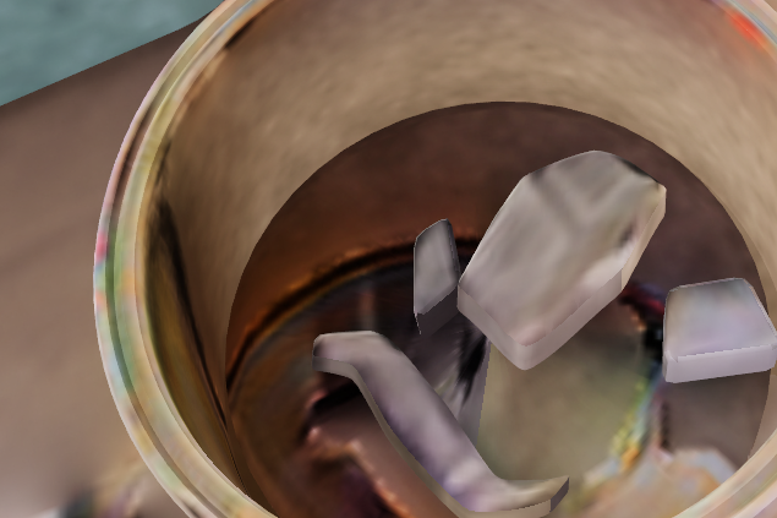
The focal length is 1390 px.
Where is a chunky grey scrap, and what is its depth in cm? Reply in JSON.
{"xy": [551, 213], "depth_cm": 30.9}
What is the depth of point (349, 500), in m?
0.313
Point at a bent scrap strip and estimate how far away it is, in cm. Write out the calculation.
Position in the image: (414, 404)
Edge pixels: (313, 344), (539, 516)
Span in pixels = sqrt((539 - 313)^2 + (516 - 344)^2) = 284 px
Actual span: about 6.3 cm
Depth = focal length * actual span / span in pixels = 1390 * 6.3 / 284 = 30.8 cm
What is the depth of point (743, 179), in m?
0.339
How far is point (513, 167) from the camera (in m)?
0.349
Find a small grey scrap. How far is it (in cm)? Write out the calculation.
Position in the image: (434, 261)
Edge pixels: (437, 221), (437, 330)
Span in pixels = 330 - 221 = 109 px
Actual span: about 2.5 cm
Depth = focal length * actual span / span in pixels = 1390 * 2.5 / 109 = 31.9 cm
